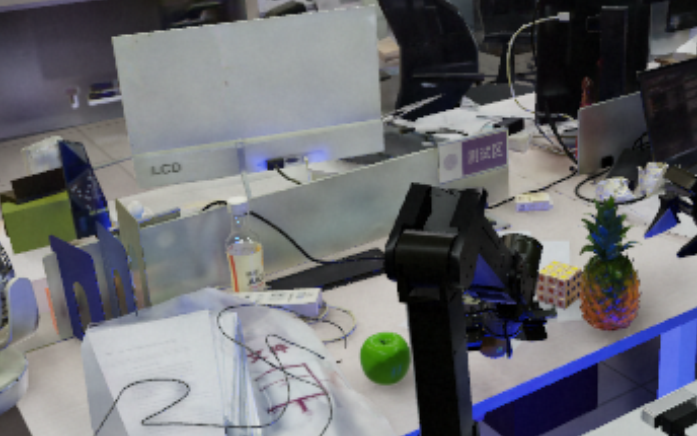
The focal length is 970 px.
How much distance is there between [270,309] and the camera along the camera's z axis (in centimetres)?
168.3

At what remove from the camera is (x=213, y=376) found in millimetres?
1440

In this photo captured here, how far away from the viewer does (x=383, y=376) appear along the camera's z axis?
1475 millimetres

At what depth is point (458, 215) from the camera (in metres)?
1.023

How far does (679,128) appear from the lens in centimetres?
214.1

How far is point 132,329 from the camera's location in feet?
5.108

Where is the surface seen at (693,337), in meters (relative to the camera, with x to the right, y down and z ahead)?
(0.693, 0.240, 1.918)

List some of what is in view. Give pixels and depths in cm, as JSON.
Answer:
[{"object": "sign", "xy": [493, 151], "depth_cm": 207.0}, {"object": "clear drink bottle", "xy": [246, 240], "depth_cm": 173.0}]

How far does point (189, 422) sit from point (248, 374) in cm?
15.9

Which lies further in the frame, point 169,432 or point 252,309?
point 252,309

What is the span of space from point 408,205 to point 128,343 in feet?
2.131

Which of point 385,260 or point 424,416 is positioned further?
point 424,416

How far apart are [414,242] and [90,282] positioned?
76.7cm

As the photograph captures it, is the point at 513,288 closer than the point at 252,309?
Yes

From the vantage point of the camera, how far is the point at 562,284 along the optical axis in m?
1.648

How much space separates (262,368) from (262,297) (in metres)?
0.222

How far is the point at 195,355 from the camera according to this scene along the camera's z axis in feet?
4.873

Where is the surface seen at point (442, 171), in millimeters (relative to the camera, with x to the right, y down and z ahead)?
(197, -97, 2021)
